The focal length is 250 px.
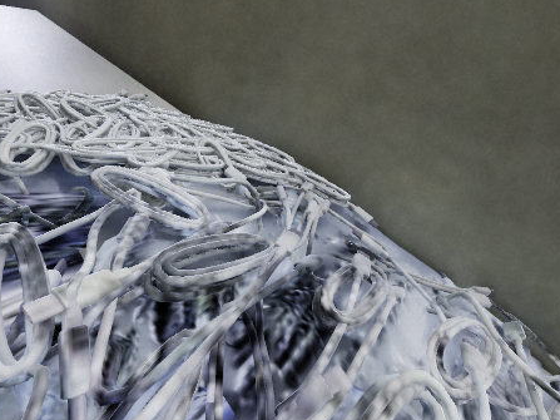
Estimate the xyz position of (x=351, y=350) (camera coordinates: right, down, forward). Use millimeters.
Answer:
(32, 65, 120)

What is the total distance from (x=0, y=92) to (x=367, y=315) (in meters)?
0.51

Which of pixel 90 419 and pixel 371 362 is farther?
pixel 371 362

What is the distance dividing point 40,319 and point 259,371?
2.88 inches

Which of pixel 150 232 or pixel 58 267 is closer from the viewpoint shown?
pixel 58 267

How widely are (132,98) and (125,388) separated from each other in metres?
0.48

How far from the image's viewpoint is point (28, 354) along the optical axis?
0.07 m

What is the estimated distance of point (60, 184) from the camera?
202 millimetres

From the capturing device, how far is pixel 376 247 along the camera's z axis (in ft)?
0.67

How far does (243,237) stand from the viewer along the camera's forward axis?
152 mm

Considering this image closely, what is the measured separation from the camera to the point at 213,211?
0.18 metres

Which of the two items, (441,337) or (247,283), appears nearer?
(247,283)

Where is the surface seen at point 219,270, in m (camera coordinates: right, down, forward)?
(-0.029, 0.028, 0.115)

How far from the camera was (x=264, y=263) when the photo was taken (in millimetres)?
120

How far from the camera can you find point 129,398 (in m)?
0.07

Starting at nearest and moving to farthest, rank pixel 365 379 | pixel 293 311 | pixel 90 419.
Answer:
1. pixel 90 419
2. pixel 365 379
3. pixel 293 311

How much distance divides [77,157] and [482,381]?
291mm

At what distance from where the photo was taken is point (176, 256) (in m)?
0.11

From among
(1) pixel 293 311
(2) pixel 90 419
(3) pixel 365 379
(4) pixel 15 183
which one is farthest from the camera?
(4) pixel 15 183

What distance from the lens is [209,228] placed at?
0.474ft

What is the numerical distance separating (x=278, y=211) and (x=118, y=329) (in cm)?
15.7

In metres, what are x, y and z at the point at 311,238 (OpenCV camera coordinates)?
(0.020, 0.020, 0.176)

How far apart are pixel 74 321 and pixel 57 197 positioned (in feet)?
0.56
